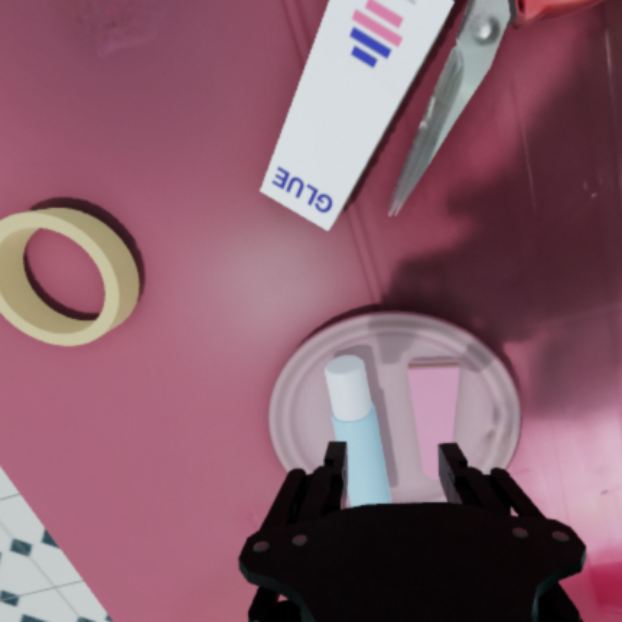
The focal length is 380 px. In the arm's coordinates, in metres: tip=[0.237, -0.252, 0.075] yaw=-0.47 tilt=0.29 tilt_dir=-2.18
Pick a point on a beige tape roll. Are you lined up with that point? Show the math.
Beige tape roll: at (18, 289)
Where the gripper would land: (390, 381)
Offset right in the picture ~ -0.213 m
Offset up in the picture ~ 0.060 m
Picture right, in the arm's axes = (cos(yaw), sin(yaw)) = (cos(-0.47), sin(-0.47)) = (0.892, -0.453)
Picture up, in the arm's axes = (-sin(yaw), cos(yaw)) = (0.453, 0.892)
Move = offset right * picture right + offset up * picture up = -0.213 * (0.892, -0.453) + 0.060 * (0.453, 0.892) = (-0.163, 0.150) m
Goal = tip + move = (0.237, -0.252) + (-0.163, 0.150) = (0.074, -0.102) m
Length of the move = sqrt((-0.163)**2 + 0.150**2) = 0.222 m
Lined up (within 0.02 m)? 0.222 >= 0.02, so no
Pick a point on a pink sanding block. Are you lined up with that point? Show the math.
Pink sanding block: at (430, 426)
Where the gripper would land: (390, 381)
Offset right in the picture ~ 0.026 m
Offset up in the picture ~ -0.024 m
Picture right, in the arm's axes = (cos(yaw), sin(yaw)) = (cos(-0.47), sin(-0.47)) = (0.892, -0.453)
Picture up, in the arm's axes = (-sin(yaw), cos(yaw)) = (0.453, 0.892)
Move = offset right * picture right + offset up * picture up = 0.026 * (0.892, -0.453) + (-0.024) * (0.453, 0.892) = (0.012, -0.033) m
Goal = tip + move = (0.237, -0.252) + (0.012, -0.033) = (0.249, -0.285) m
Length of the move = sqrt(0.012**2 + (-0.033)**2) = 0.035 m
Lined up (within 0.02 m)? 0.035 >= 0.02, so no
